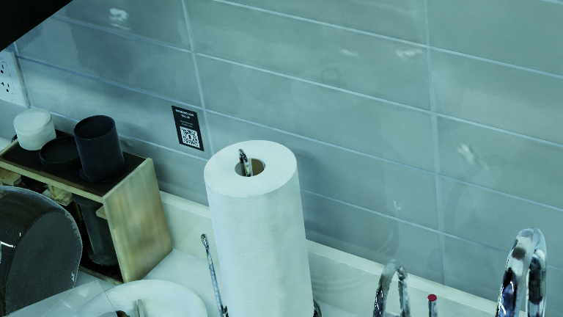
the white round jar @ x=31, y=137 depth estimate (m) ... 2.1
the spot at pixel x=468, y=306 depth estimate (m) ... 1.8
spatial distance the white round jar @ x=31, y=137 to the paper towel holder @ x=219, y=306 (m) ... 0.5
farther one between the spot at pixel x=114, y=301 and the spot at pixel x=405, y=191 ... spot at pixel x=114, y=301
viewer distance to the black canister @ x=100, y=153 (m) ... 2.0
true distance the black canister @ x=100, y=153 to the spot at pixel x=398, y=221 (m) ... 0.5
